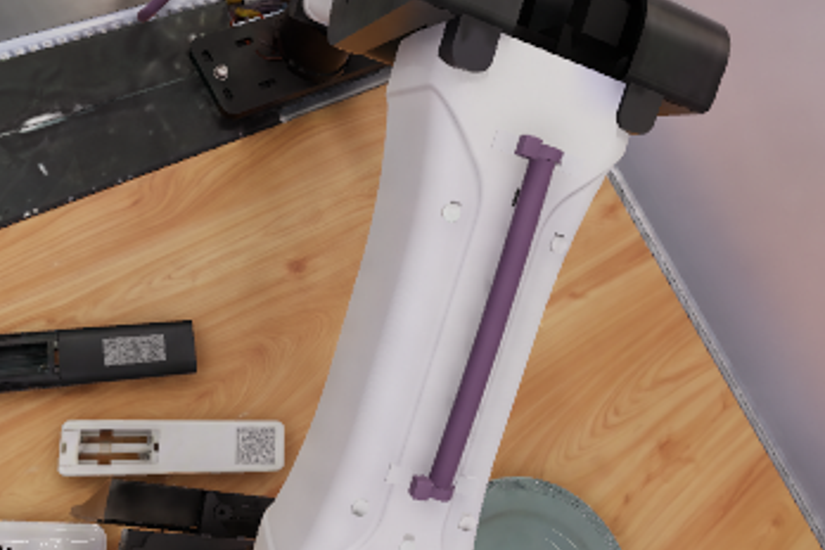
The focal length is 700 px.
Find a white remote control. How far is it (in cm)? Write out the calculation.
Pixel: (119, 442)
Opposite edges: (59, 448), (283, 448)
Size in pixels = 283 - 59 = 224 px
Real size ~ 14.9 cm
Depth = focal length * real size / size in pixels = 700 * 14.9 / 224 = 46.6 cm
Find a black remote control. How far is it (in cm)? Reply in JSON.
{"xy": [131, 349], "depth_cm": 48.9}
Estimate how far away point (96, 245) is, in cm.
51.3
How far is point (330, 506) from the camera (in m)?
0.197
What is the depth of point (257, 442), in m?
0.500
